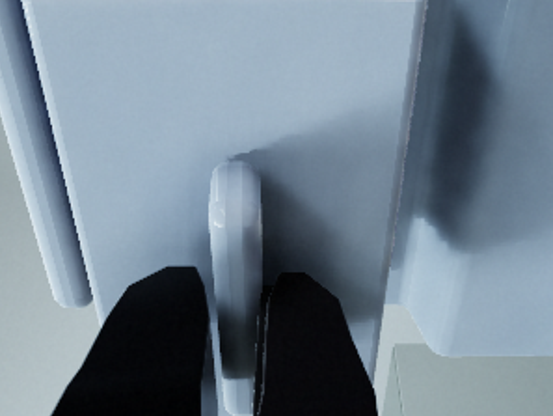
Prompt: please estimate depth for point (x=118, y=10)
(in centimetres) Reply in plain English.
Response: The z-distance from the camera to point (x=118, y=10) is 9.8 centimetres.

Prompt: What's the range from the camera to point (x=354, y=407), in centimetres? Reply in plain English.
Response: The range from the camera to point (x=354, y=407) is 10.1 centimetres.

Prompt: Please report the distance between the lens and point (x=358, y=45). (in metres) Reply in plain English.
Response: Point (x=358, y=45) has a depth from the camera of 0.101 metres.

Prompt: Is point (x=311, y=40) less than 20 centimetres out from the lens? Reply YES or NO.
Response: YES

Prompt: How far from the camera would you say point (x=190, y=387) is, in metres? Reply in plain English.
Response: Point (x=190, y=387) appears at a camera distance of 0.098 metres.

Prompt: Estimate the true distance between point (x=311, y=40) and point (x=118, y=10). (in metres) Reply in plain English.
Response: The distance separating point (x=311, y=40) and point (x=118, y=10) is roughly 0.024 metres.

